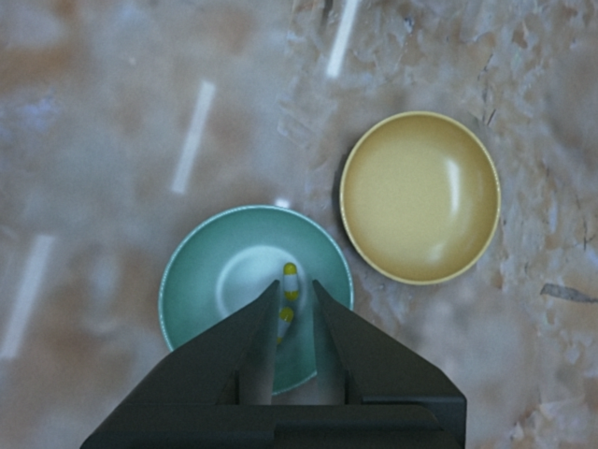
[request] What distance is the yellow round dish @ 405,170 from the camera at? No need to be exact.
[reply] About 15cm.
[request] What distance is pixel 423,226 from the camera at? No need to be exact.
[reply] About 15cm.
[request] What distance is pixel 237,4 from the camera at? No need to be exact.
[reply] About 14cm.
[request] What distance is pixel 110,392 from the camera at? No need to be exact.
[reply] About 13cm.
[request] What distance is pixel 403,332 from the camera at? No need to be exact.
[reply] About 15cm.
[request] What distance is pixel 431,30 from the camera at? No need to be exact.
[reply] About 15cm.
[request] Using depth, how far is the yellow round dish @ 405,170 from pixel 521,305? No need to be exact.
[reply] About 13cm.
